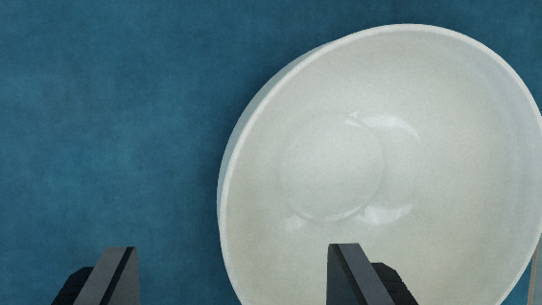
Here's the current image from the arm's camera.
Robot: what's my move to the surface at (365, 139) in my own frame, on all axes? (in centimeters)
Answer: right: 5.5 centimetres, then up: 1.3 centimetres, then forward: 11.8 centimetres
If the gripper moves 5 centimetres in the direction it points, is it still short of the surface at (494, 184), or not?
Answer: yes
Give me the side offset to the surface at (339, 223), measured from the fingertips. (in centimeters)
Answer: right: 4.5 centimetres
Is the surface at (494, 184) leftward or rightward of the gripper?
Answer: right
How far ahead of your fingertips is the surface at (339, 223), counting only the way the gripper faces? (in centimeters)
Answer: 11.4 centimetres
